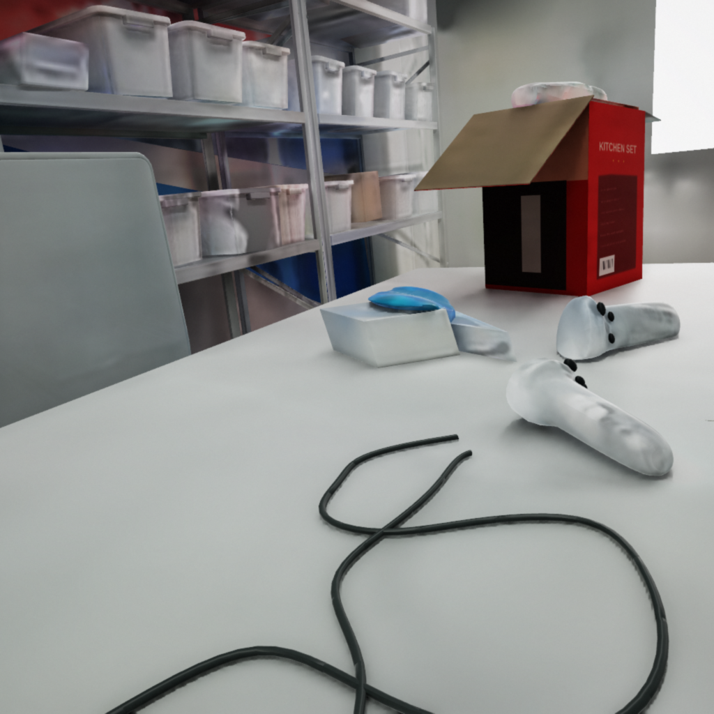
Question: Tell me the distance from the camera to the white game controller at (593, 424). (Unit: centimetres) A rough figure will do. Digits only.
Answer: 38

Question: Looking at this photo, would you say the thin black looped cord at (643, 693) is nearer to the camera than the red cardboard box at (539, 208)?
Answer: Yes

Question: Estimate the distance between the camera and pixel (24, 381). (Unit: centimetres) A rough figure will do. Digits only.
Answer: 69

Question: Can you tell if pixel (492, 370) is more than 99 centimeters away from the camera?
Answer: No

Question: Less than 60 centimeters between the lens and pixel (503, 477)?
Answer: Yes

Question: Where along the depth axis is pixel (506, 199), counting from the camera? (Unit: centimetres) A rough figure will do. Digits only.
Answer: 94

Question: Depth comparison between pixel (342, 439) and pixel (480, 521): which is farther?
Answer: pixel (342, 439)

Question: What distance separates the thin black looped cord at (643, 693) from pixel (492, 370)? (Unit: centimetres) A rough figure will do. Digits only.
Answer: 39

